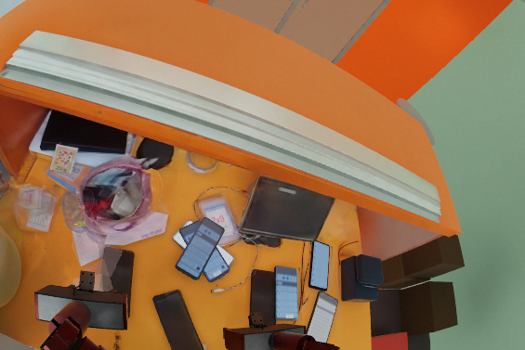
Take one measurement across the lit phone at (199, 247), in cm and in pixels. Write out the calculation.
Real size ≈ 6.8 cm
Edges: (188, 241), (211, 255)
Size in pixels = √((211 − 188)² + (255 − 241)²) = 27 px
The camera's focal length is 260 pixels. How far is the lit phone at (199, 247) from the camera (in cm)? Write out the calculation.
Depth = focal length × real size ÷ size in pixels = 260 × 6.8 ÷ 27 = 65.5 cm
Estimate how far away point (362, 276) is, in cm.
74.3
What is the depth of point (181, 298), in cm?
57.2
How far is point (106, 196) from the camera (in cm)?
53.6
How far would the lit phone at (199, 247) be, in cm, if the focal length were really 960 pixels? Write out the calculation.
Depth = focal length × real size ÷ size in pixels = 960 × 6.8 ÷ 27 = 241.8 cm
